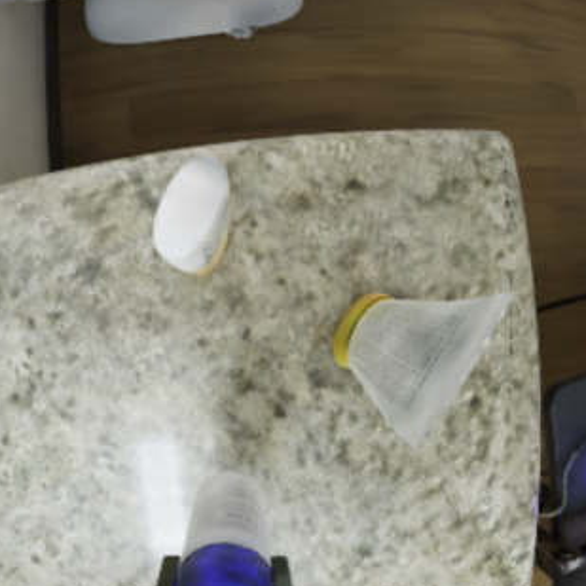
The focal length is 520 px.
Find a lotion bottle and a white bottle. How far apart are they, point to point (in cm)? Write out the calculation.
Lotion bottle: pixel (236, 518), depth ≈ 20.4 cm
White bottle: pixel (200, 238), depth ≈ 18.0 cm
Gap in the image plane ≈ 10.9 cm
Depth gap = 20.4 - 18.0 = 2.4 cm
Straight-line distance = √(gap in the image plane² + depth gap²) = √(10.9² + 2.4²) = 11.2 cm
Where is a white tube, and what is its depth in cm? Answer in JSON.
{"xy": [421, 366], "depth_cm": 17.2}
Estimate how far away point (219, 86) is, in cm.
108.5
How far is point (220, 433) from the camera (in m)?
0.308
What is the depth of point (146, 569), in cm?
31.9
